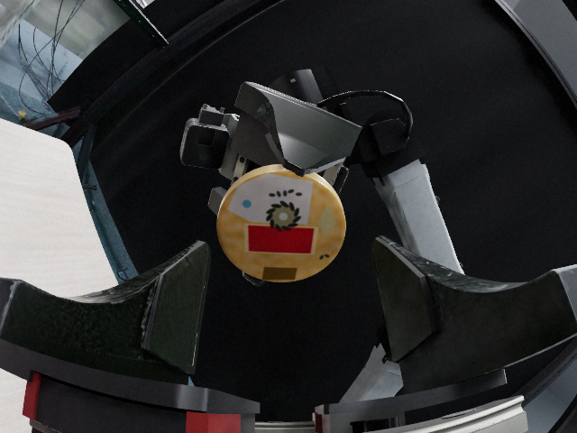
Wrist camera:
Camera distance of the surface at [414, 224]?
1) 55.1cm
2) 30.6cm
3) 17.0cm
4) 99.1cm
2)
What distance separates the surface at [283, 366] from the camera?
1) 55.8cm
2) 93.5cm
2)
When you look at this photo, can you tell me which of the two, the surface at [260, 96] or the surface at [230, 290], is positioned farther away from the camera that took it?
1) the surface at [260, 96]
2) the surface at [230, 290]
2)
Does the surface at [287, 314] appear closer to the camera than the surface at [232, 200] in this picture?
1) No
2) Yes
1)
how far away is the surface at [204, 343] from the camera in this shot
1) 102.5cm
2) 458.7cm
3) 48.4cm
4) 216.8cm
1)
